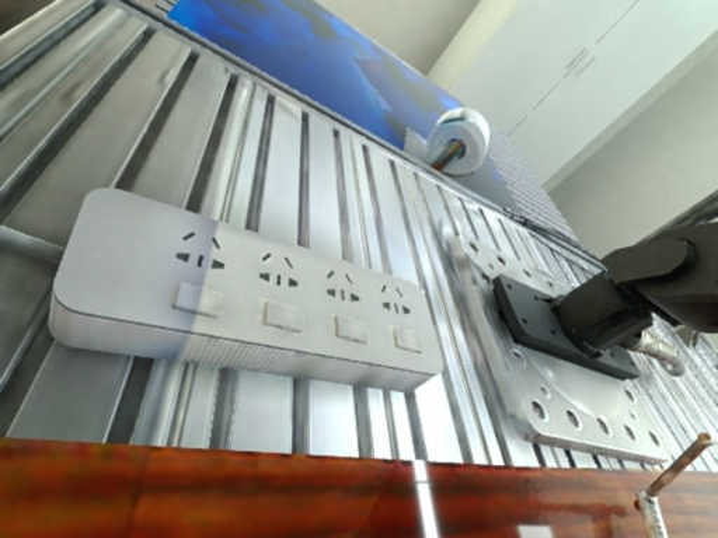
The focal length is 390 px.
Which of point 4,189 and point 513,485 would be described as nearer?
point 4,189

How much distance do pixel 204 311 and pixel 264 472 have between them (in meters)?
0.078

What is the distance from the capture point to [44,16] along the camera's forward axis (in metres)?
0.288

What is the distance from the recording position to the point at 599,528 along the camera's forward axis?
280 mm

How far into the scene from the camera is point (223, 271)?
198 millimetres

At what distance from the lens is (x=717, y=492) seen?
16.55 inches

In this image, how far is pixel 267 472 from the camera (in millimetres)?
178

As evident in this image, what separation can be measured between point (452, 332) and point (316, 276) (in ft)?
0.497

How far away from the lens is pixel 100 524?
0.448 feet

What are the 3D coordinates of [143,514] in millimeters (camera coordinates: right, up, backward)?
(-80, -91, -145)

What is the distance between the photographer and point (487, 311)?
13.88 inches

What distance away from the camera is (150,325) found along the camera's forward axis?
16.1cm

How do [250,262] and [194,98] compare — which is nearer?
[250,262]

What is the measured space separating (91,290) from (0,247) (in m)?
0.060

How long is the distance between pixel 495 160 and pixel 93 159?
1179mm

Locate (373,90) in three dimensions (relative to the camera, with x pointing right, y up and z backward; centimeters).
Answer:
(3.6, 44.2, -96.1)

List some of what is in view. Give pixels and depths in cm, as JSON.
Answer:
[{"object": "white paper roll", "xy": [473, 126], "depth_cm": 70.3}, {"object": "white power strip", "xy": [348, 310], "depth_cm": 23.2}]

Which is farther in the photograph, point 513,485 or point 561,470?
point 561,470
